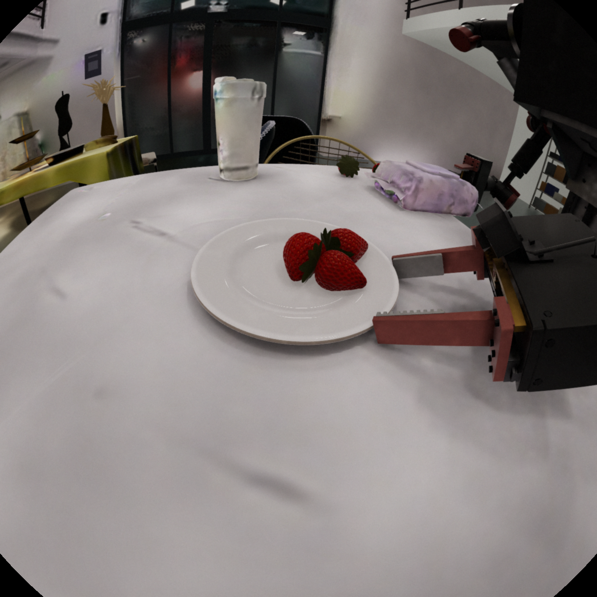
The distance separating the strawberry at 326,271 and the gold chair at 282,146 is roughly 90.7 cm.
A straight line from pixel 537,125 to the white drink container at 243,125 would be 80.1 cm long.
From the viewpoint of this photo, pixel 256,114 is 33.4 cm away.
The real-world distance between pixel 330,330 and pixel 394,339 is approximately 3.9 cm.
The photo places the white drink container at 243,125 at a depth of 33.4 cm.
